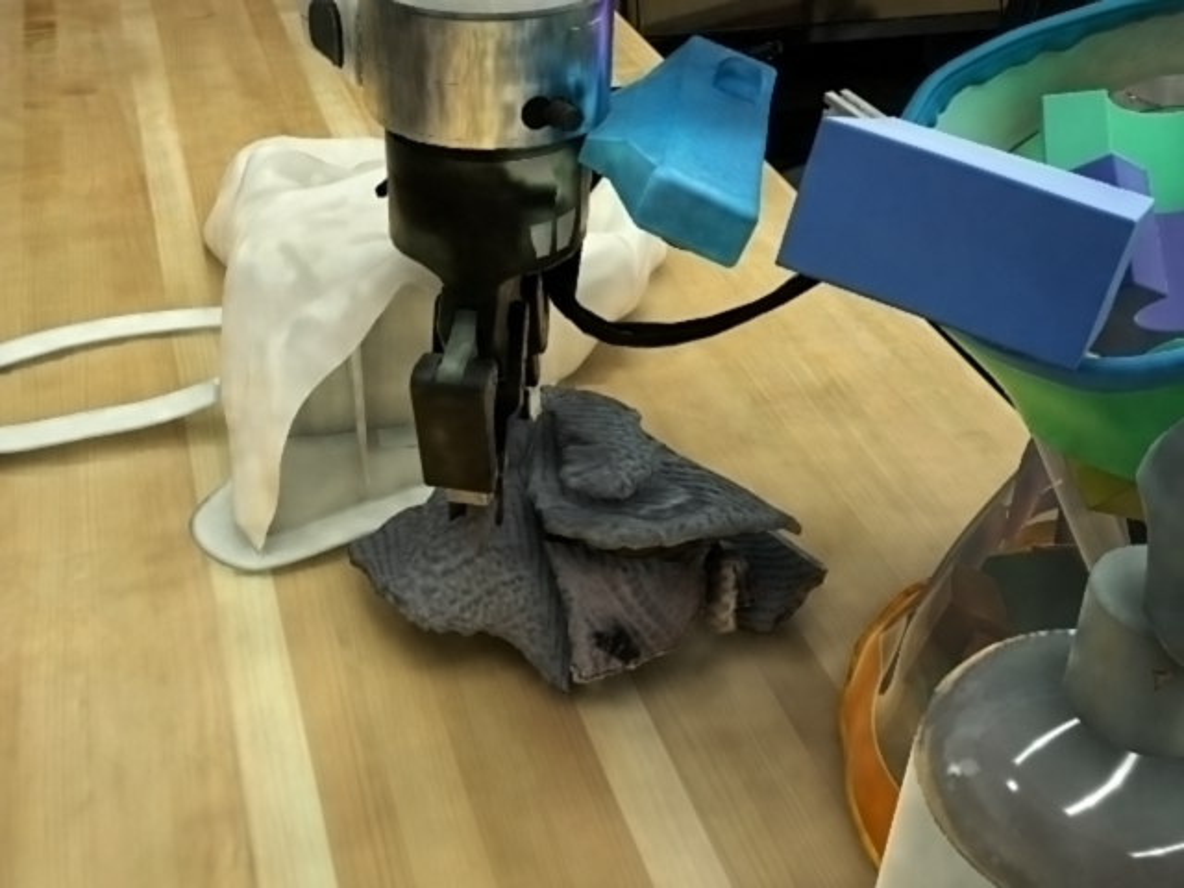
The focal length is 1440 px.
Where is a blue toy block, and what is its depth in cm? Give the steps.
Location: (1025, 246)
Endpoints: (801, 182), (1118, 287)
Size in the image = √((1118 - 801)² + (287 - 182)²) = 334 px
Actual size ≈ 7.4 cm
Depth = focal length · actual size / size in the image = 1440 · 7.4 / 334 = 31.9 cm
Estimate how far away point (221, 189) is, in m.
0.901
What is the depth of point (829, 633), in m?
0.613
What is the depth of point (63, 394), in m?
0.746
